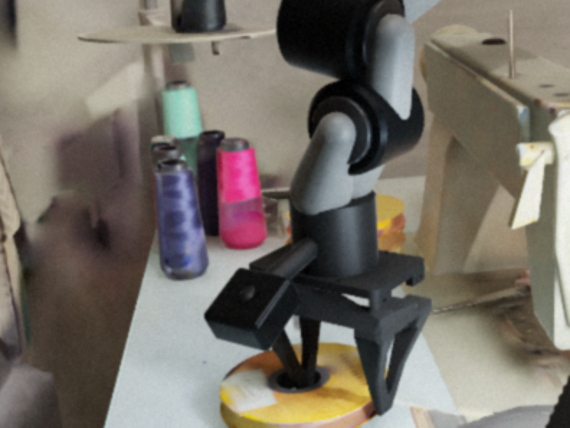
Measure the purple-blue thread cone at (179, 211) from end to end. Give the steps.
True size ≈ 12.0 cm
Edges: (174, 158), (186, 280)
Size in the image = √((186 - 174)² + (280 - 158)²) = 123 px
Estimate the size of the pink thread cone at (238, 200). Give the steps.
True size ≈ 11.8 cm
Edges: (231, 137), (245, 249)
Size in the image = √((245 - 231)² + (249 - 137)²) = 113 px
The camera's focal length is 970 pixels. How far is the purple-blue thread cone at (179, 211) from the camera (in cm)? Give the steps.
Depth = focal length × true size / size in the image = 970 × 12.0 / 123 = 94.6 cm
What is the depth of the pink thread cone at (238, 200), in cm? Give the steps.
Depth = focal length × true size / size in the image = 970 × 11.8 / 113 = 101.3 cm
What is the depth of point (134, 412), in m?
0.693
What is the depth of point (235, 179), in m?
1.003
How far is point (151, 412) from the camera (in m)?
0.692
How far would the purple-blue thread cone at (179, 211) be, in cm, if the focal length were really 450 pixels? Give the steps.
Depth = focal length × true size / size in the image = 450 × 12.0 / 123 = 43.9 cm
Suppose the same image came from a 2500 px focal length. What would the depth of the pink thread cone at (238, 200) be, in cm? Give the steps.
Depth = focal length × true size / size in the image = 2500 × 11.8 / 113 = 261.1 cm
